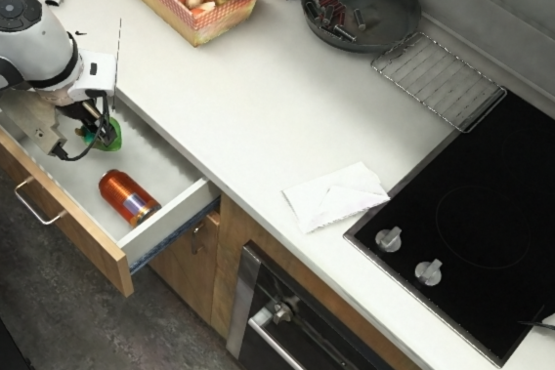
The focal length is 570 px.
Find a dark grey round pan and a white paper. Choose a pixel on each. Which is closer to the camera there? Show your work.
Dark grey round pan: pixel (380, 11), depth: about 119.6 cm
White paper: pixel (359, 192), depth: about 94.9 cm
Depths: 94.9 < 119.6
Closer to the camera: white paper
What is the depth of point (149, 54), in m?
1.091
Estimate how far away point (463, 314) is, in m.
0.861
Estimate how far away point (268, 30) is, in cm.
114.8
